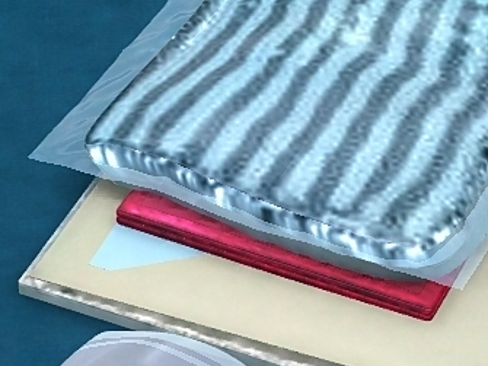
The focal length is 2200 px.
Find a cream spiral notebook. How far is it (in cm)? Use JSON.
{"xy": [207, 295], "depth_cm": 99.8}
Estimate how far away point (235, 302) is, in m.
0.995
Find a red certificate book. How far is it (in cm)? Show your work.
Pixel: (191, 222)
Opposite edges: (119, 204), (441, 305)
Apparent size = sqrt((441 - 119)^2 + (305 - 204)^2) = 337 px
Actual size ≈ 15.9 cm
Depth = focal length * actual size / apparent size = 2200 * 15.9 / 337 = 103.8 cm
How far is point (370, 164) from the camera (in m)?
1.018
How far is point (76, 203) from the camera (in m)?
1.049
